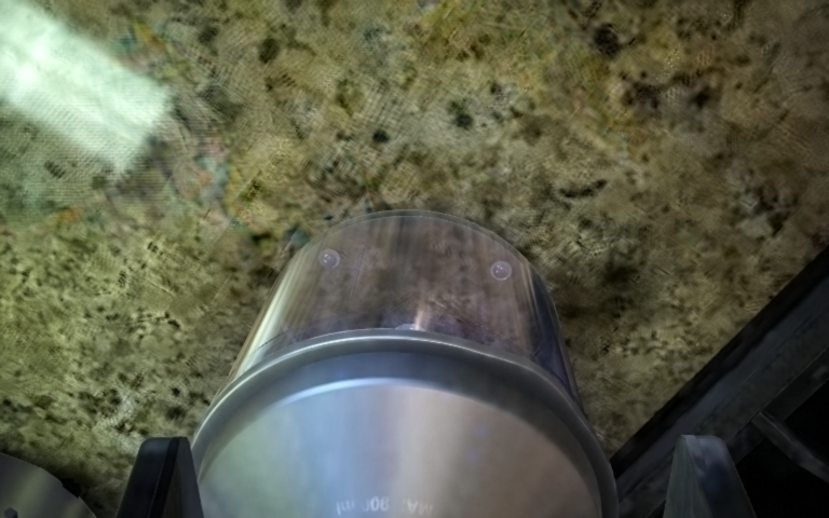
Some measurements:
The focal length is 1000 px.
Q: From the jaws, how far left or right is the clear container located at x=370, y=266?
A: Left by 1.7 centimetres
Q: In the end effector's frame, what displacement reaches the point at x=423, y=454?
A: Left by 0.0 centimetres, down by 7.4 centimetres, forward by 8.8 centimetres
Q: Euclidean distance, fingertips → the point at x=384, y=398?
A: Approx. 11.7 centimetres
